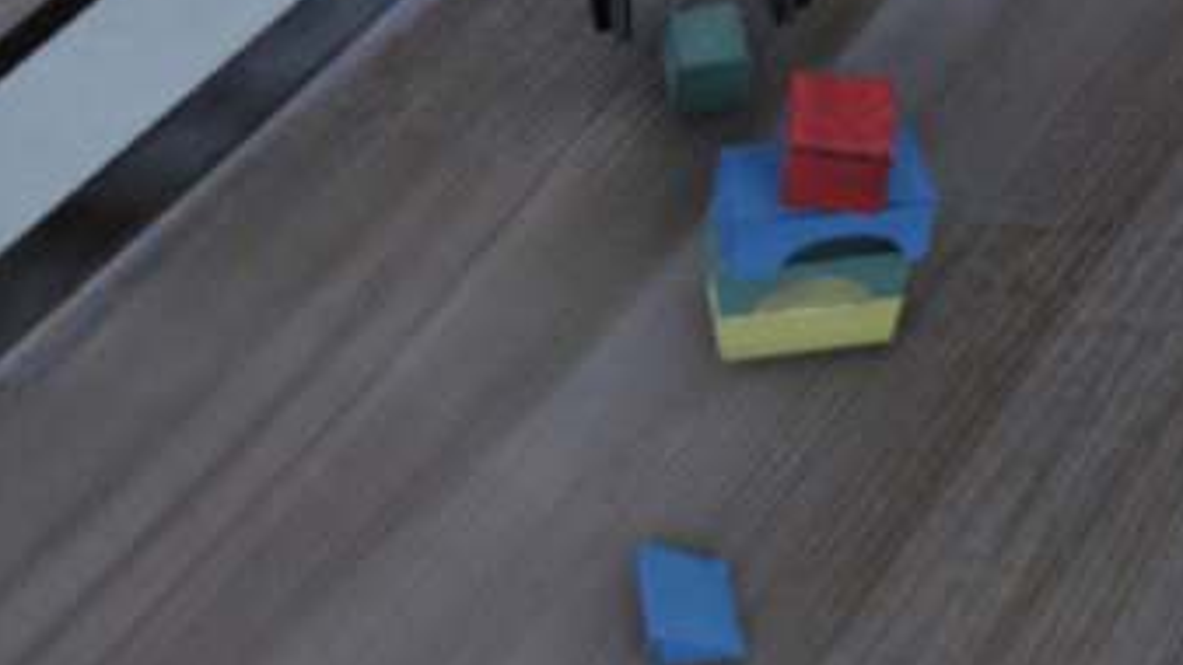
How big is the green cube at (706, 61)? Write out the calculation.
True size ≈ 4.0 cm
Opposite edges: (699, 7), (713, 107)
Size in the image = √((713 - 699)² + (107 - 7)²) = 101 px
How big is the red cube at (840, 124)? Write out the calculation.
True size ≈ 3.8 cm
Opposite edges: (833, 209), (845, 77)
Size in the image = √((845 - 833)² + (209 - 77)²) = 133 px
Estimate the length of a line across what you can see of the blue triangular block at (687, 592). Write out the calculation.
True size ≈ 3.2 cm
Opposite edges: (682, 553), (699, 664)
Size in the image = √((699 - 682)² + (664 - 553)²) = 112 px
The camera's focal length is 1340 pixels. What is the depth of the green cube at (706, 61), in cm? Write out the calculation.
Distance from the camera = focal length · true size / size in the image = 1340 · 4.0 / 101 = 53.1 cm
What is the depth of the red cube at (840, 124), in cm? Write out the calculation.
Distance from the camera = focal length · true size / size in the image = 1340 · 3.8 / 133 = 38.3 cm
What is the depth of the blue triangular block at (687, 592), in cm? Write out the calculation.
Distance from the camera = focal length · true size / size in the image = 1340 · 3.2 / 112 = 38.3 cm
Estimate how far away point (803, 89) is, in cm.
38.7
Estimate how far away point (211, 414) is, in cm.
47.9
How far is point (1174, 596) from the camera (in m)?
0.410
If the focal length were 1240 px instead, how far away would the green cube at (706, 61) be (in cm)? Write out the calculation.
Distance from the camera = focal length · true size / size in the image = 1240 · 4.0 / 101 = 49.1 cm
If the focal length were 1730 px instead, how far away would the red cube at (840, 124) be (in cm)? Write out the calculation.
Distance from the camera = focal length · true size / size in the image = 1730 · 3.8 / 133 = 49.4 cm
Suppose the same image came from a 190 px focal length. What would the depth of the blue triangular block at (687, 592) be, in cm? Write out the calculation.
Distance from the camera = focal length · true size / size in the image = 190 · 3.2 / 112 = 5.4 cm
